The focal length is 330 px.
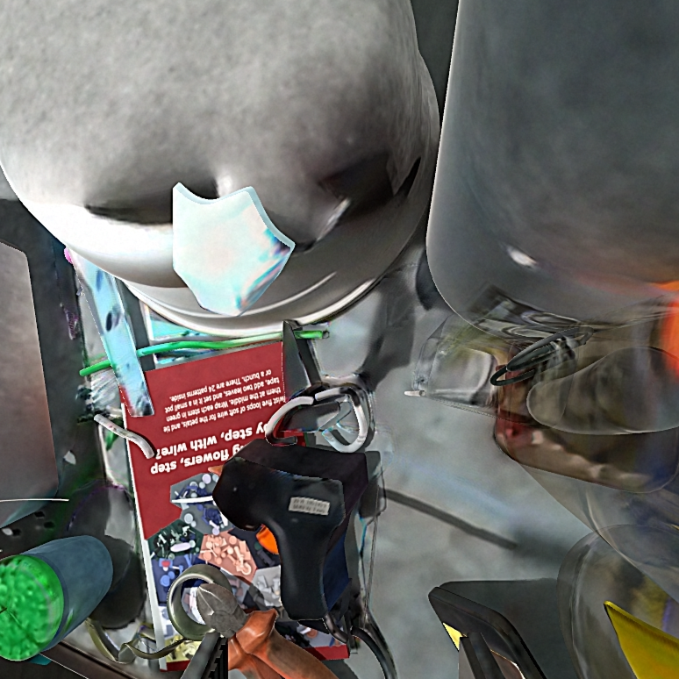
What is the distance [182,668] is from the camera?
262 millimetres

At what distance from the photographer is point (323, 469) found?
237 millimetres

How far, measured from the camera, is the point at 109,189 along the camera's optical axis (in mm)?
186

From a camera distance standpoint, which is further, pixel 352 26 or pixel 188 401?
pixel 188 401

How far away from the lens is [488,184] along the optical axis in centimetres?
10.6

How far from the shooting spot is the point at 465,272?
17.3cm

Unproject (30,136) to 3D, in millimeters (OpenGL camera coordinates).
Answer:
(-175, 114, -201)

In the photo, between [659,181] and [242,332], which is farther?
[242,332]

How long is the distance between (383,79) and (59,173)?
18.4 centimetres

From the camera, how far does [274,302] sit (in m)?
0.252

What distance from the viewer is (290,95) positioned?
16.9 cm

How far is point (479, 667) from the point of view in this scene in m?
0.092

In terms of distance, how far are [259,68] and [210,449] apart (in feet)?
0.849

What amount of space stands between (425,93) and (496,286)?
179mm

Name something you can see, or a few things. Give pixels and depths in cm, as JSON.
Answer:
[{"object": "orange handled cutting pliers", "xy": [275, 652], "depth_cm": 22.9}, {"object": "blue pot", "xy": [72, 571], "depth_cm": 25.6}, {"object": "black glue gun", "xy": [301, 504], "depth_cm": 23.0}, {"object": "light blue ruler", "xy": [122, 353], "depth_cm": 29.7}]

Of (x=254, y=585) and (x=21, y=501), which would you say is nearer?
(x=254, y=585)

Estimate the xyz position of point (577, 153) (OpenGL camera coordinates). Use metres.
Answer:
(0.050, 0.039, -0.070)

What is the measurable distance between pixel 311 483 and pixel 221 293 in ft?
0.474
